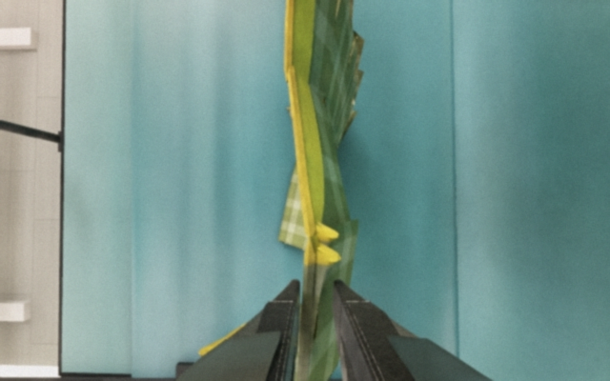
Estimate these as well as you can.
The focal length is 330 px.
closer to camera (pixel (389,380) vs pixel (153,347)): Pixel (389,380).
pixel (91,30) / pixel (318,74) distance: 23.7 inches.
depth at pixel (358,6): 22.9 inches.
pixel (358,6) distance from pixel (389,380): 24.9 inches.
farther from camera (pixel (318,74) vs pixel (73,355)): Pixel (73,355).
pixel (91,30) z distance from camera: 23.6 inches.
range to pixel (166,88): 23.2 inches.
